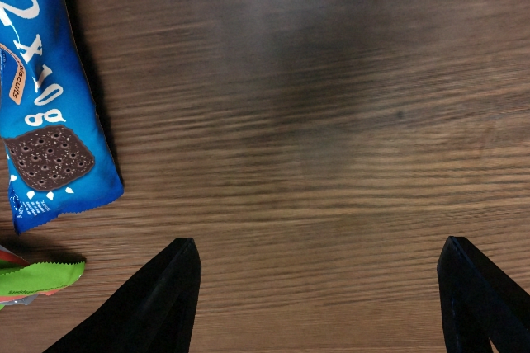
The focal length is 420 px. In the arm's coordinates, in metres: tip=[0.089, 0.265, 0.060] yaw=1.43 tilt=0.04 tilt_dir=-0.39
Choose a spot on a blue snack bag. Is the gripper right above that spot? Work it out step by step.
Blue snack bag: pixel (43, 148)
Spot straight below the gripper: (318, 44)
Offset right in the picture ≈ -0.135 m
Offset up in the picture ≈ -0.037 m
Picture right, in the arm's axes = (cos(yaw), sin(yaw)) = (cos(1.43), sin(1.43)) = (0.140, 0.990)
Picture up, in the arm's axes = (-sin(yaw), cos(yaw)) = (-0.990, 0.140)
Move = offset right × picture right + offset up × picture up = -0.135 × (0.140, 0.990) + (-0.037) × (-0.990, 0.140) = (0.018, -0.139) m
Goal = tip + move = (0.089, 0.265) + (0.018, -0.139) = (0.107, 0.126) m
Length of the move = √(0.018² + (-0.139)²) = 0.140 m
Lined up (within 0.02 m)? 0.140 ≥ 0.02, so no
